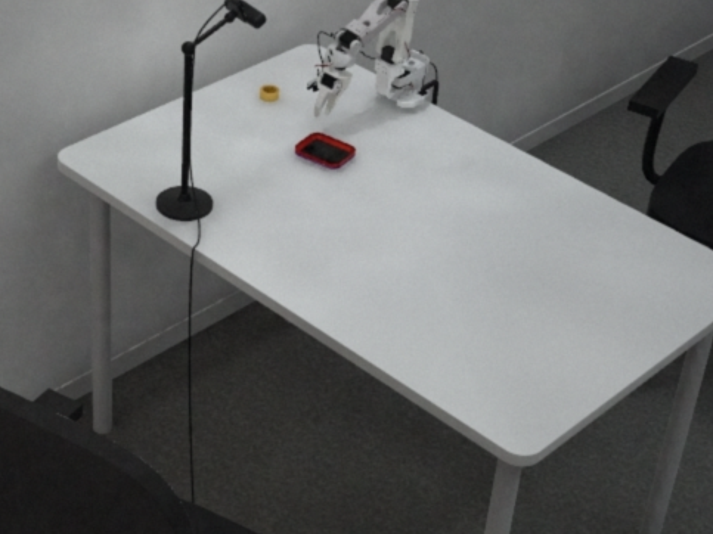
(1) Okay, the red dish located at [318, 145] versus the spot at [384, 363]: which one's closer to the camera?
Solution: The spot at [384, 363]
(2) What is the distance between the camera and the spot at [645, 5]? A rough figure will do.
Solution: Approximately 16 ft
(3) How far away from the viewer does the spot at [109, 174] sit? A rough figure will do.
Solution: Approximately 10 ft
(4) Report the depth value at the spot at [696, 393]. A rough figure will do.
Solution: Approximately 11 ft
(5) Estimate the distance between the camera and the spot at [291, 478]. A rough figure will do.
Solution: Approximately 12 ft
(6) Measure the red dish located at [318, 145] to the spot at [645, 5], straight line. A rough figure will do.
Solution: Approximately 6 ft
